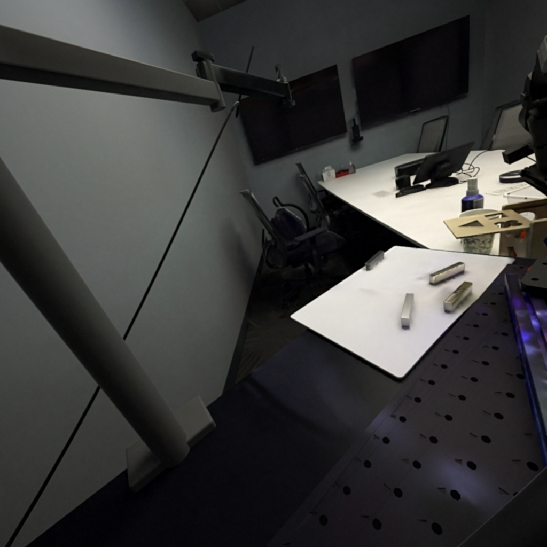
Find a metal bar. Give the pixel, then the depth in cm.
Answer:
(406, 305), 33.5 cm

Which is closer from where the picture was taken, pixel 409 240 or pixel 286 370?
pixel 286 370

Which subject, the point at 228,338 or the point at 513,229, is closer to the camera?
the point at 513,229

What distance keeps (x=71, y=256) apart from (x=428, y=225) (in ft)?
3.918

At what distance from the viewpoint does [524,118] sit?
19.35 inches

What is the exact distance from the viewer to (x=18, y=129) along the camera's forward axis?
0.620 meters

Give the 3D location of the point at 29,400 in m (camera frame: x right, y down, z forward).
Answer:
(-0.501, 0.261, 0.509)

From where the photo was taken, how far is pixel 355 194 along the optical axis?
1.894 metres

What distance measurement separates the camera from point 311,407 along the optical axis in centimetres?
26.5

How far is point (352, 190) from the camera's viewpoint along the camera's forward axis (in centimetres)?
206.6

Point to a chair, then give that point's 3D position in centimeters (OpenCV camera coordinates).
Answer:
[309,254], at (26.1, -14.1, 179.5)

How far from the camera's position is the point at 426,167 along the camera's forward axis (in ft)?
4.496

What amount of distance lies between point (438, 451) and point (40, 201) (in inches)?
35.49

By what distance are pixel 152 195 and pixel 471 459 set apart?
1.267 m

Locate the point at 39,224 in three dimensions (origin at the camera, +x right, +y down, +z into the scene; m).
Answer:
(-0.160, -0.033, 0.169)

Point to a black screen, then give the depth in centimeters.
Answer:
(432,170), 139.8 centimeters

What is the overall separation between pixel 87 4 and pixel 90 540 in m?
1.645

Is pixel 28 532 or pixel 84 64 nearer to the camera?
pixel 84 64

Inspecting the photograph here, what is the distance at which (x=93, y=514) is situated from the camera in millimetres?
232

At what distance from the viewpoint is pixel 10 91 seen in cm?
62.5

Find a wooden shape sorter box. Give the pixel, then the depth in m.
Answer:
[537, 228], 0.478 m
